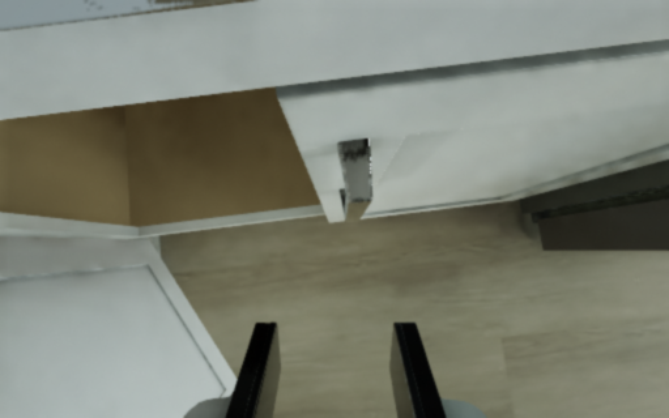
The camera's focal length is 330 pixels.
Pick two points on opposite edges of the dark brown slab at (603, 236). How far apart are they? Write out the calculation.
Actual size ≈ 7.1 cm
Opposite edges: (603, 209), (603, 252)
Size in pixels = 252 - 209 = 43 px
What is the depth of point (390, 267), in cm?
77.2
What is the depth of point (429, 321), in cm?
75.5
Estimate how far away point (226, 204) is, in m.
0.654
